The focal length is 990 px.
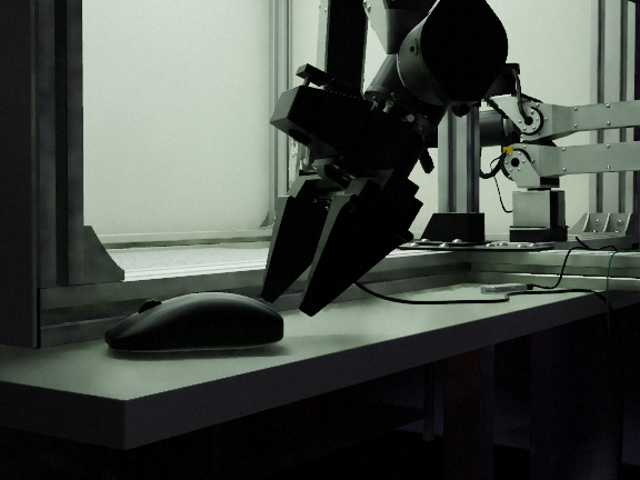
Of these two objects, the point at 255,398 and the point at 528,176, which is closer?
the point at 255,398

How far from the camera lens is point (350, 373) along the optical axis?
25.80 inches

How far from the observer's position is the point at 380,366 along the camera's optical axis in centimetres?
68.9

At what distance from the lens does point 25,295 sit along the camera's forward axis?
643mm

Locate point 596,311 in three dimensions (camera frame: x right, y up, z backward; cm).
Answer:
(30.1, -7.8, -108.9)

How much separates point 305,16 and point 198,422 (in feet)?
5.887

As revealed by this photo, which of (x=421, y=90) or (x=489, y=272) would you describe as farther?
(x=489, y=272)

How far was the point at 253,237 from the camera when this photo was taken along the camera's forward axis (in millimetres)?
2141

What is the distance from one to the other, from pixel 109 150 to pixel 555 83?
33.65 inches

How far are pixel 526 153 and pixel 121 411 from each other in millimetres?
1106

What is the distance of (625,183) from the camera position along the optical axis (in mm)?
1812

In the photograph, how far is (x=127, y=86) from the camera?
1.844 meters

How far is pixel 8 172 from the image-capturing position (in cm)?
64.8

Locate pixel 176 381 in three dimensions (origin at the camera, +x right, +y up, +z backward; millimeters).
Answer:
(-77, -76, -529)

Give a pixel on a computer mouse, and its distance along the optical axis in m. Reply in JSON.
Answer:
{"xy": [240, 331], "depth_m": 0.630}

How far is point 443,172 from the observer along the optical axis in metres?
1.240

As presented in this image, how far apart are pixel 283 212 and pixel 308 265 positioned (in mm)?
43

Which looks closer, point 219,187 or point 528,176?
point 528,176
